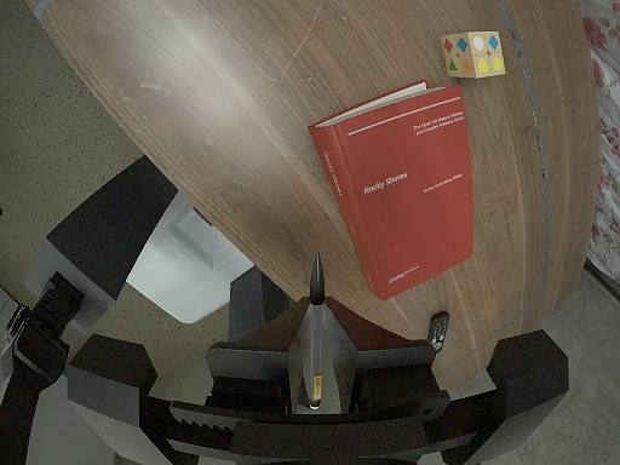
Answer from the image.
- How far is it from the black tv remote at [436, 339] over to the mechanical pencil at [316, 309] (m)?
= 0.44
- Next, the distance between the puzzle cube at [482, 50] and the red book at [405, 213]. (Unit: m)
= 0.20
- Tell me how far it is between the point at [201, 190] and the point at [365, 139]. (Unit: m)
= 0.17
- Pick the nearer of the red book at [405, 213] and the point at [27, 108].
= red book at [405, 213]
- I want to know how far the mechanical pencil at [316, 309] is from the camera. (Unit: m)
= 0.15
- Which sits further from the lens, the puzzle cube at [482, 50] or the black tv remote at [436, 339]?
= black tv remote
